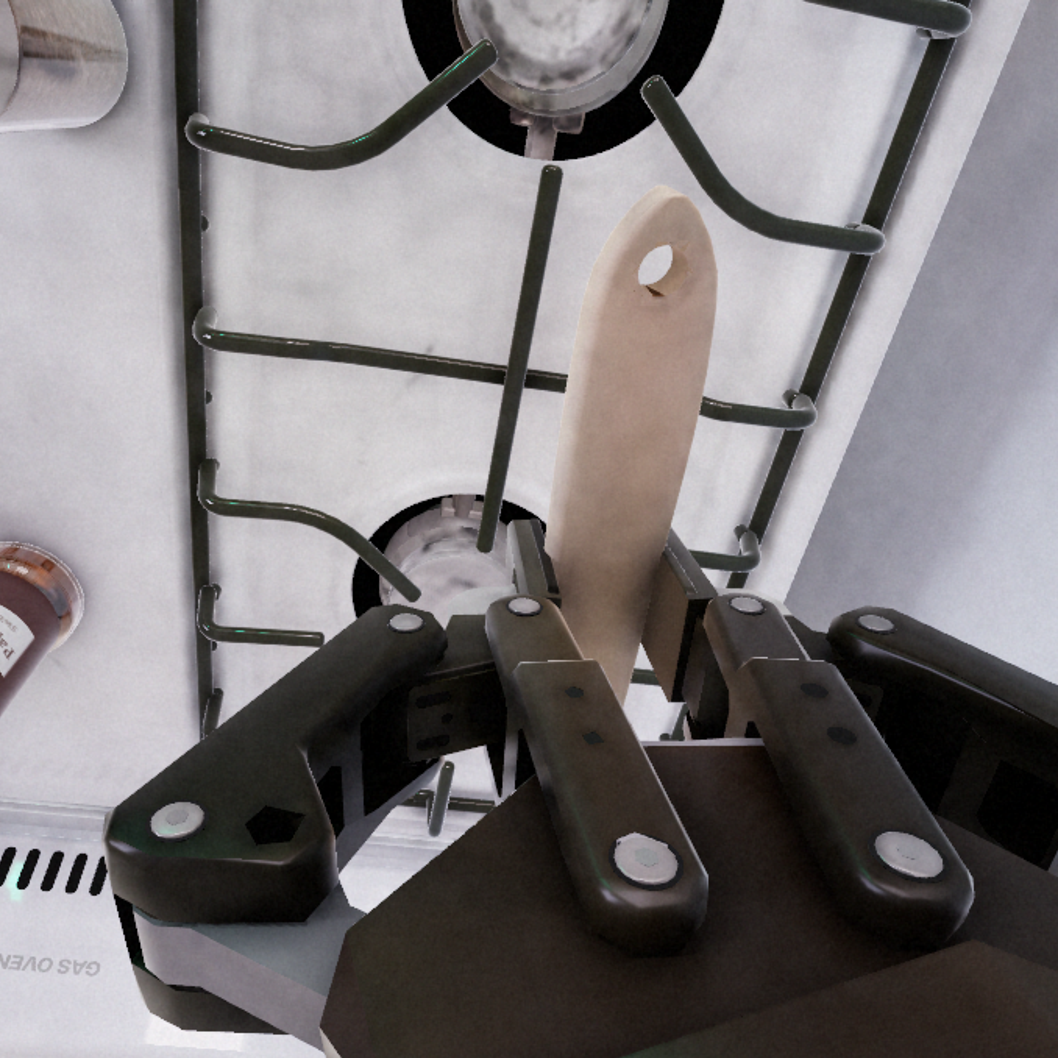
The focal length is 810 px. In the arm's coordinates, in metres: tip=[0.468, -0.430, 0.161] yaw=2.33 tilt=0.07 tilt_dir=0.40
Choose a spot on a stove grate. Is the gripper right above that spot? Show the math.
Stove grate: at (202, 133)
Spot straight below the gripper: (535, 388)
Gap right in the image: about -0.102 m
Gap up in the image: about 0.073 m
Image right, in the arm's axes = (cos(yaw), sin(yaw)) = (cos(2.33), sin(2.33)) = (-0.688, 0.725)
Image up, in the arm's axes = (-sin(yaw), cos(yaw)) = (-0.725, -0.688)
Move = gap right * image right + gap up * image up = -0.102 * (-0.688, 0.725) + 0.073 * (-0.725, -0.688) = (0.017, -0.124) m
New position = tip + move = (0.468, -0.430) + (0.017, -0.124) = (0.485, -0.554) m
Distance to move = sqrt(0.017^2 + (-0.124)^2) = 0.125 m
Lined up (within 0.02 m)? 0.125 >= 0.02, so no
